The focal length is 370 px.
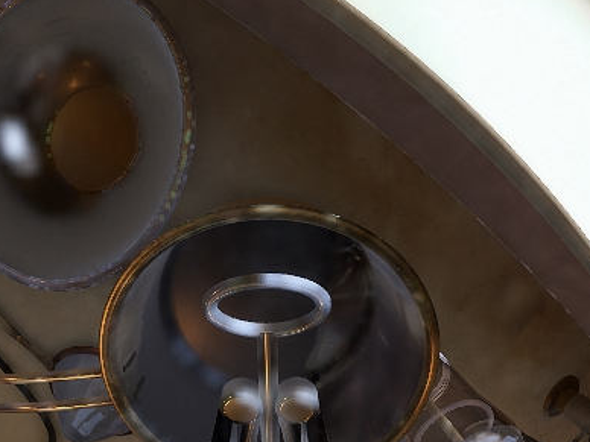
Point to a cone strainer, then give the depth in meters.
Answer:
(67, 363), 0.250 meters

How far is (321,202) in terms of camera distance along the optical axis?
0.268 meters

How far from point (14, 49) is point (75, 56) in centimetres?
5.1

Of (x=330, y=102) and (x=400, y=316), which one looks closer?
(x=400, y=316)

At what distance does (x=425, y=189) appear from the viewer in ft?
0.894

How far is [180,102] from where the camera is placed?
0.696ft

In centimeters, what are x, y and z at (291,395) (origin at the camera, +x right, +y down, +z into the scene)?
(-0.1, 6.2, 12.2)

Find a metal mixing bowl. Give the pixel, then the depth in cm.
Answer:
[88,87], 24.3 cm

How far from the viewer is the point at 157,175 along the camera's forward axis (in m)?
0.240

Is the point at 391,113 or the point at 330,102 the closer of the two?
the point at 391,113

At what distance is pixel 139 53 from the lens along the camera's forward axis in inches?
8.75

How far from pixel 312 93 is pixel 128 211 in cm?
15.8

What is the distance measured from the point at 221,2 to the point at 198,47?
0.039 meters

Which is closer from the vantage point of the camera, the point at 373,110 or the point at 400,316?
the point at 400,316

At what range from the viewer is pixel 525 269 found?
0.948 feet

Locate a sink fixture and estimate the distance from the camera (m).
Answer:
[561, 392], 0.306 m

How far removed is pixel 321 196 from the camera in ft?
0.878

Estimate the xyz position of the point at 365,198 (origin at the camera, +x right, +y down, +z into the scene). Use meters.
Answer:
(0.052, -0.016, 0.270)

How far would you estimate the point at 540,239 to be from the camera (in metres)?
0.211

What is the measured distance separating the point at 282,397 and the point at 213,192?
17.2 cm
